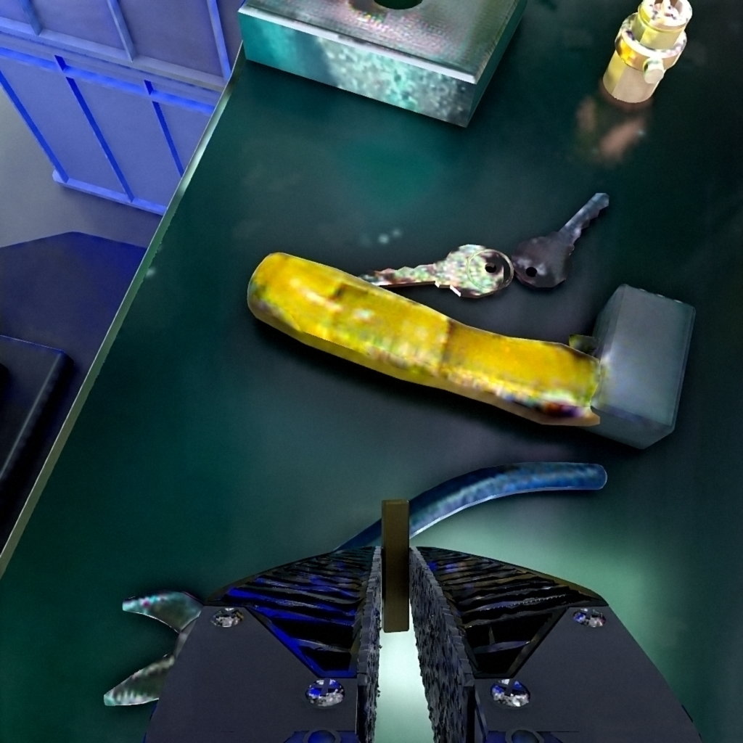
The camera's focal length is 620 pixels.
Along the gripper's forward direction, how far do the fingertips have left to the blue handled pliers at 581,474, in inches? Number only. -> 2.0
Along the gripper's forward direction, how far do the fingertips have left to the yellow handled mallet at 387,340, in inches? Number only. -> 2.3
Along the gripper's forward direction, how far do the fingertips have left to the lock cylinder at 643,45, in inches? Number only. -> 4.4
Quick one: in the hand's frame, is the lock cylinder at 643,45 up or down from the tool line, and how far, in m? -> 0.167 up
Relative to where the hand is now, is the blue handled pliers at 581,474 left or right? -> right
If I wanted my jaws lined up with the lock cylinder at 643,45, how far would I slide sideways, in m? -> 0.103 right
